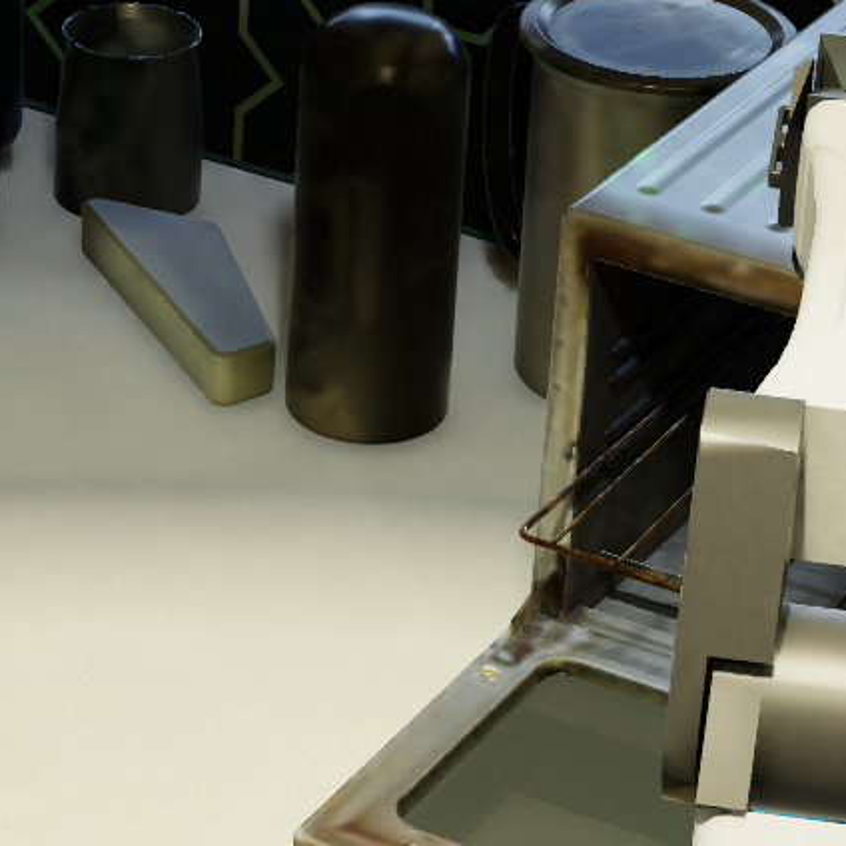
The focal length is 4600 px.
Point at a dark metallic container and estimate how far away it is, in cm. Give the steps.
Position in the image: (142, 114)
Opposite edges: (56, 110), (201, 110)
Apparent size = 201 - 56 = 145 px
True size ≈ 7.3 cm
Depth = focal length · true size / apparent size = 4600 · 7.3 / 145 = 231.6 cm
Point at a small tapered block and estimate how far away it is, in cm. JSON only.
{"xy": [212, 336], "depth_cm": 217.6}
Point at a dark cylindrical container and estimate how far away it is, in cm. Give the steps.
Position in the image: (404, 146)
Opposite edges: (367, 444), (388, 2)
Apparent size = √((388 - 367)² + (444 - 2)²) = 442 px
True size ≈ 21.0 cm
Depth = focal length · true size / apparent size = 4600 · 21.0 / 442 = 218.6 cm
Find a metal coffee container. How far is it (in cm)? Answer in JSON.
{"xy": [677, 30], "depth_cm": 216.2}
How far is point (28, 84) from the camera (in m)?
2.454
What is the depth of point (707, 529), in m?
1.333
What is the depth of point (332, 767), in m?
1.899
